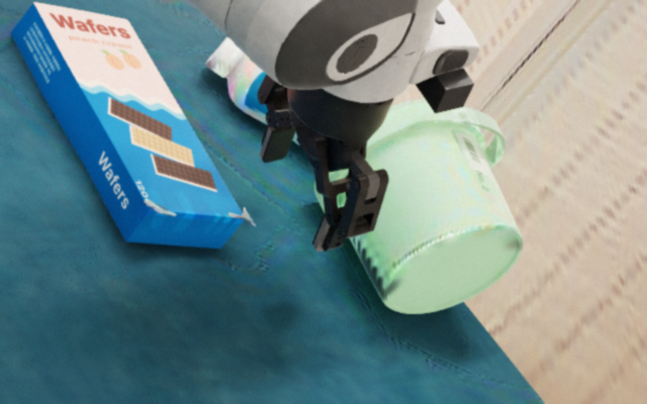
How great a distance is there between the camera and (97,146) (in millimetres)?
1167

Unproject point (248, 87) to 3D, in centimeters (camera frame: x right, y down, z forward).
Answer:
(-6.4, -9.8, 135.0)

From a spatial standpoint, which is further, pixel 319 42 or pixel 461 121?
pixel 461 121

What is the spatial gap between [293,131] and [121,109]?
5.35 inches

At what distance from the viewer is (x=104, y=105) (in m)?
1.183

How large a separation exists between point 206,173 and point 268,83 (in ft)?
0.273

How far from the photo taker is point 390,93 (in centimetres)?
108.7

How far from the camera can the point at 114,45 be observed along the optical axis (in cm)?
125.2

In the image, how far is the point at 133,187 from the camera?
113.7 centimetres

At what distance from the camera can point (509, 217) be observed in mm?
1262

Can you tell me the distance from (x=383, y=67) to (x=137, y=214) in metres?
0.213

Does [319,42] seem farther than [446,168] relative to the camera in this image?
No

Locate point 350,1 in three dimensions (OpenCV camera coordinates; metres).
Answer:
(0.016, -0.120, 0.942)

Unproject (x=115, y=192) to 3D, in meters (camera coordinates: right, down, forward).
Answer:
(-0.151, -0.007, 1.151)

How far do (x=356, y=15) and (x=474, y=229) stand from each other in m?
0.329

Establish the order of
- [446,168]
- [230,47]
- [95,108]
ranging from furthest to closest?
[230,47], [446,168], [95,108]

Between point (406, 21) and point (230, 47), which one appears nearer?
point (406, 21)

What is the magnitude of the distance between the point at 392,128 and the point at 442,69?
15.3cm

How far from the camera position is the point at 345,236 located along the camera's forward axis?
3.788 ft

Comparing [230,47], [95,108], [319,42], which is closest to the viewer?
[319,42]

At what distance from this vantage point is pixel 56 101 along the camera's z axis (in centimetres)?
119.9

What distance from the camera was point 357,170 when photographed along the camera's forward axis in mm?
1133

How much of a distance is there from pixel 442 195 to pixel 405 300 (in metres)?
0.103
